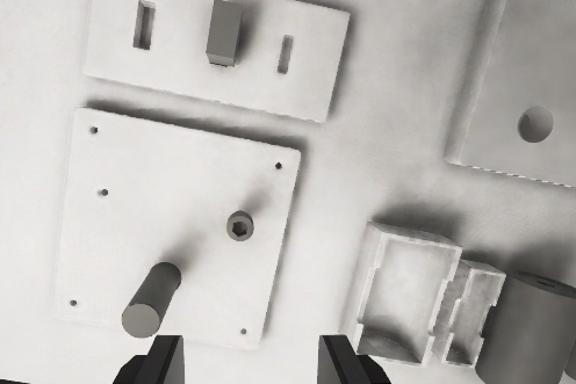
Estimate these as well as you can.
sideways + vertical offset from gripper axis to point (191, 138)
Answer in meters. Left by 0.028 meters / up by 0.062 meters
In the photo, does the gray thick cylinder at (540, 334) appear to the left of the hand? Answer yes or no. No
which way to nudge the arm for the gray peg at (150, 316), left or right Left
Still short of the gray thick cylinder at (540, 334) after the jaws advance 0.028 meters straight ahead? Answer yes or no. Yes
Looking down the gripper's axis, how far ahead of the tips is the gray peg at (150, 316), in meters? 0.039 meters
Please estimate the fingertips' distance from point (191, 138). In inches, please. 4.2 inches
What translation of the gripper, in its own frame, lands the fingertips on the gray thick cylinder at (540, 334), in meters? Right by 0.137 meters / down by 0.029 meters / forward by 0.062 meters
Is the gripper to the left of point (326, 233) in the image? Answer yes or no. Yes
